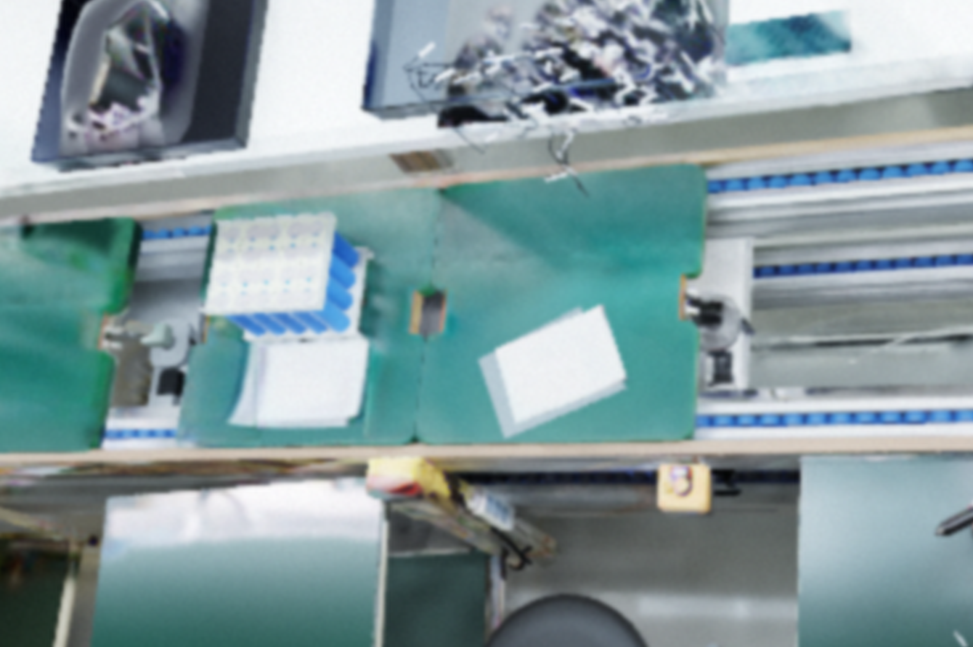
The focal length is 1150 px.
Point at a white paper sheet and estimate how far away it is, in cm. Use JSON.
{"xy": [513, 375], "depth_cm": 198.6}
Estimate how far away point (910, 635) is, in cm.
172.2
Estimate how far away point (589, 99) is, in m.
1.423
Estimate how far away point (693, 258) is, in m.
1.943
